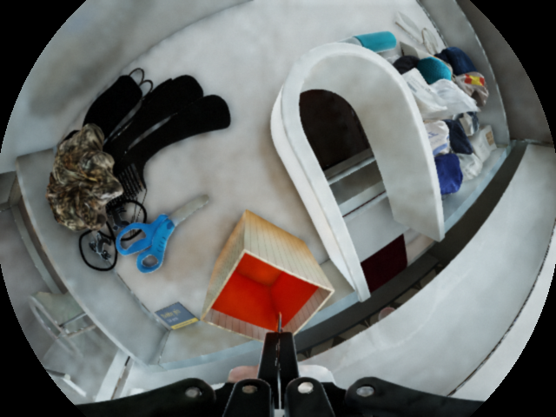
As far as I can tell, the wooden box seen at (254, 285) is eight inches from the camera.
From the camera's viewpoint, the closer of the spot at pixel (141, 359) and the spot at pixel (385, 311) is the spot at pixel (141, 359).
Seen from the camera, the spot at pixel (95, 300) lies at a depth of six inches.
Of the two, the spot at pixel (209, 410) and the spot at pixel (287, 352), the farther is the spot at pixel (287, 352).
The distance between the lens and the spot at pixel (398, 380) is three inches.
The spot at pixel (374, 228) appears at a camera distance of eleven inches.
